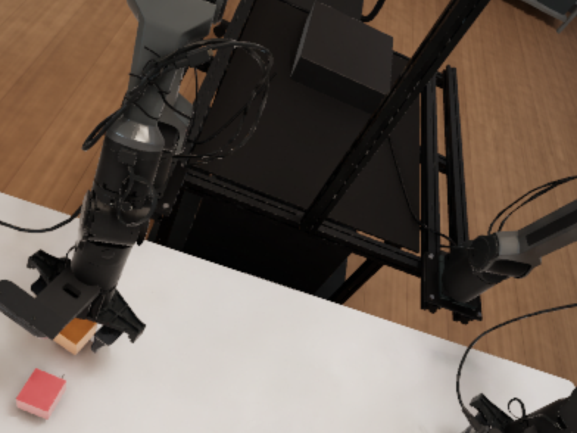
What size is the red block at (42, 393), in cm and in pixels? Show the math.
Physical size ≈ 4.4 cm
Edges: (25, 384), (57, 402)
Size in the image = sqrt((57 - 25)^2 + (402 - 384)^2) = 37 px
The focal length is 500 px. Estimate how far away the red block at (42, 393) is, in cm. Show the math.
Distance from the camera = focal length * physical size / size in the image = 500 * 4.4 / 37 = 59.5 cm
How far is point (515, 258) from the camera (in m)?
0.815
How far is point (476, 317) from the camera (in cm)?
94.7
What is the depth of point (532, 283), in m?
2.256
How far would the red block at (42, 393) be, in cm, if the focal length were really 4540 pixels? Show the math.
Distance from the camera = focal length * physical size / size in the image = 4540 * 4.4 / 37 = 539.9 cm
